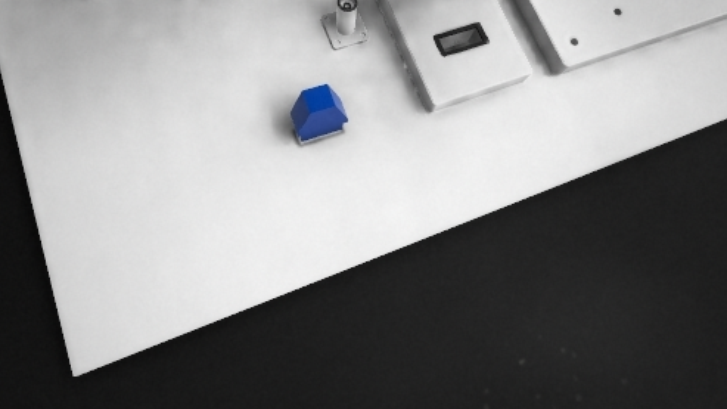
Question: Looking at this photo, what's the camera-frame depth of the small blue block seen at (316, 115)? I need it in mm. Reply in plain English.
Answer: About 130 millimeters from the camera.

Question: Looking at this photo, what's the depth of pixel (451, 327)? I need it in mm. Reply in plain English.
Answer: About 148 millimeters from the camera.

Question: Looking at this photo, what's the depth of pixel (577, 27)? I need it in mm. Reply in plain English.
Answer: About 168 millimeters from the camera.

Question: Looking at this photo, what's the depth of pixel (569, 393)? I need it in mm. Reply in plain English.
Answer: About 148 millimeters from the camera.

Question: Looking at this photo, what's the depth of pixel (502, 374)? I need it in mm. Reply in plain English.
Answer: About 146 millimeters from the camera.

